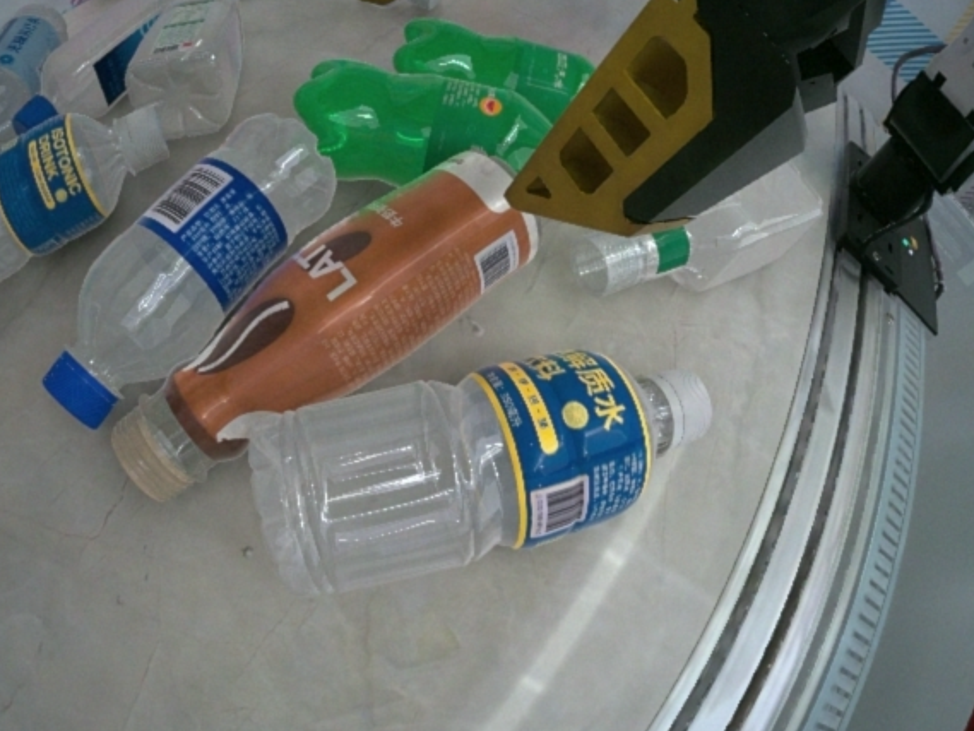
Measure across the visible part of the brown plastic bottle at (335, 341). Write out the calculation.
Actual size ≈ 5.2 cm
Endpoints: (283, 263), (364, 385)
Size in the image = √((364 − 283)² + (385 − 263)²) = 146 px
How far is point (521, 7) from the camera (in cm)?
39.0
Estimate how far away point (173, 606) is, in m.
0.153
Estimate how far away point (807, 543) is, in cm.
21.4
